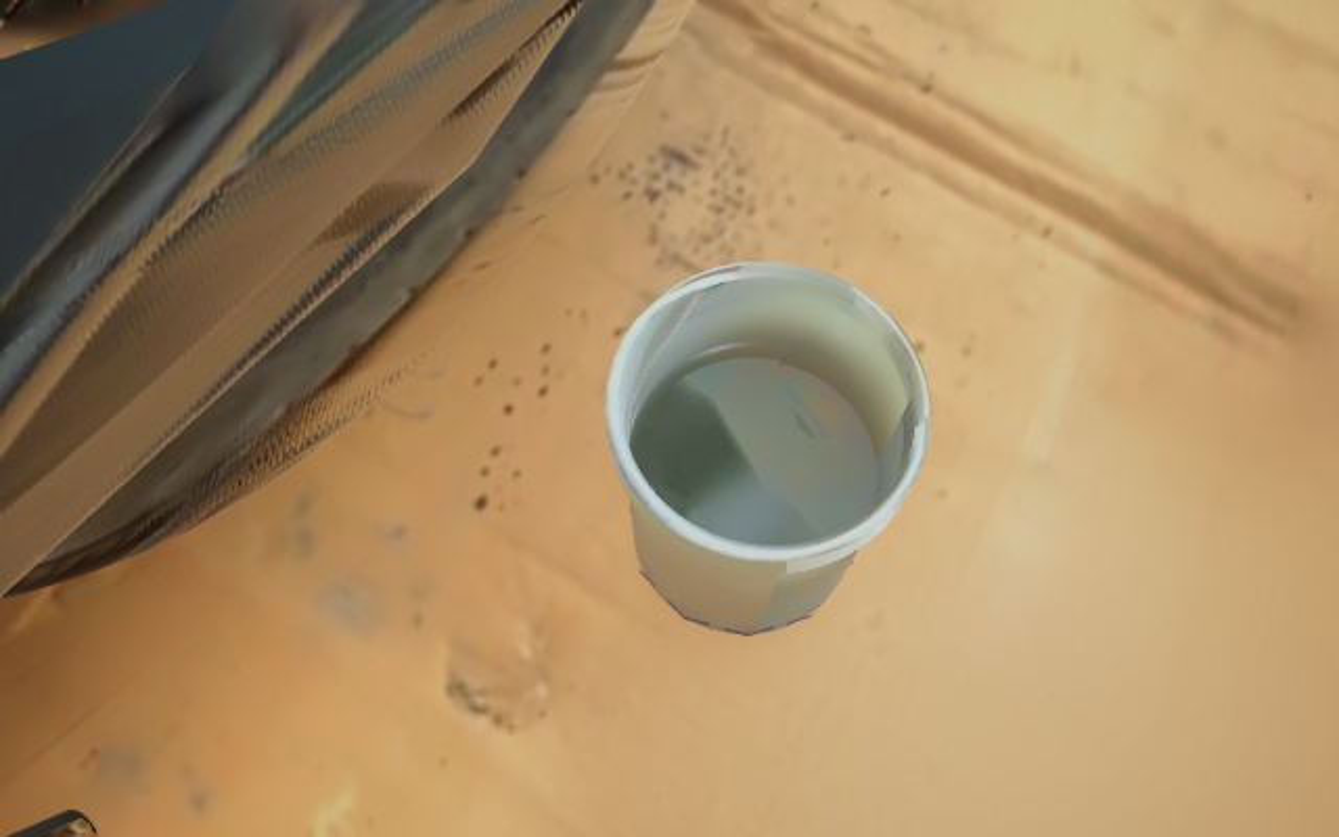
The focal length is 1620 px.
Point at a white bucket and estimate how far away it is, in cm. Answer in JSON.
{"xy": [747, 402], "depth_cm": 67.8}
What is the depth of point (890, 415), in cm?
64.2
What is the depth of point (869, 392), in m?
0.66
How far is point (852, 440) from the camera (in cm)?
67.3
